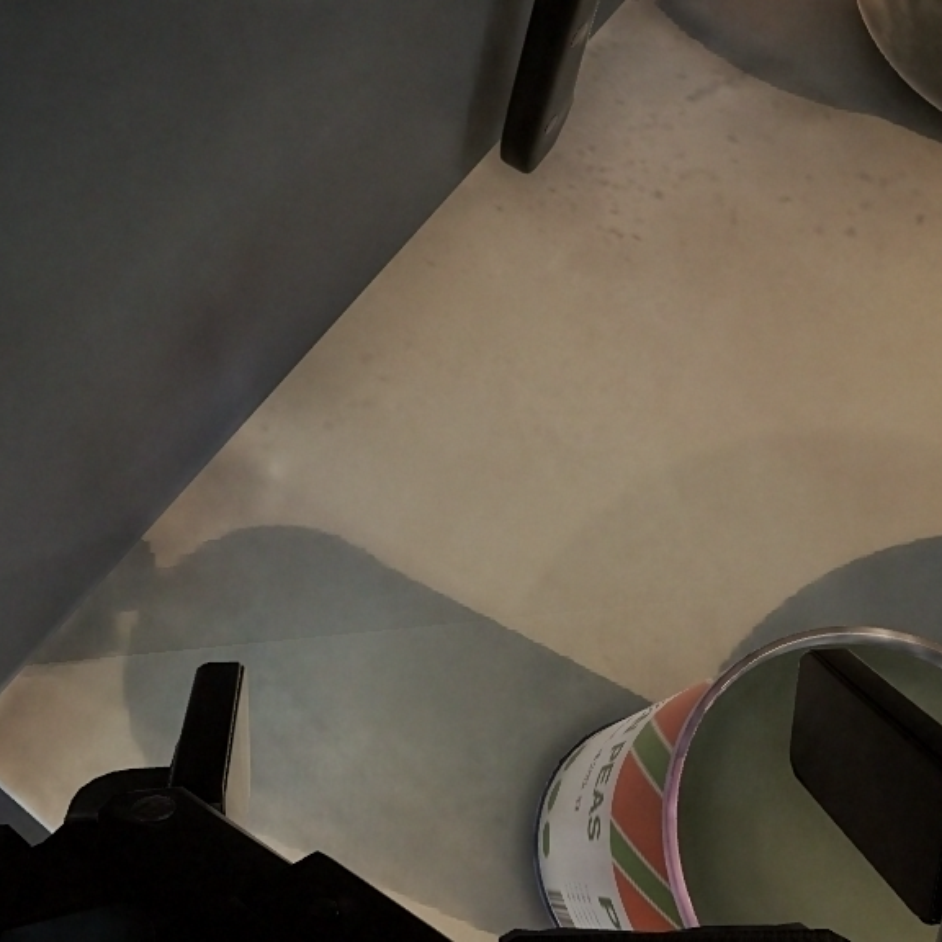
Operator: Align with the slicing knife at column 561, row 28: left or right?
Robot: right
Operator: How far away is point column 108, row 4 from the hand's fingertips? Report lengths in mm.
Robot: 124
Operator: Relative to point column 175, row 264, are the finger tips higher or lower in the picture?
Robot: Lower.
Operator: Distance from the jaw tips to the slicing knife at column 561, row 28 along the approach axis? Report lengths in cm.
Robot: 13.0
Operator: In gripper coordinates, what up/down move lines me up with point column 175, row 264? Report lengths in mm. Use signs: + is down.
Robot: -65
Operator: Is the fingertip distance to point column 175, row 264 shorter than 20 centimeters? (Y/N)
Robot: Y.
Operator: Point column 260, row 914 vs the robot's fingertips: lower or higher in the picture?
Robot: Lower.
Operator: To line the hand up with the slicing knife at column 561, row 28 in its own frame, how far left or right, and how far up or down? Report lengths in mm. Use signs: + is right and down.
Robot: [35, -124]
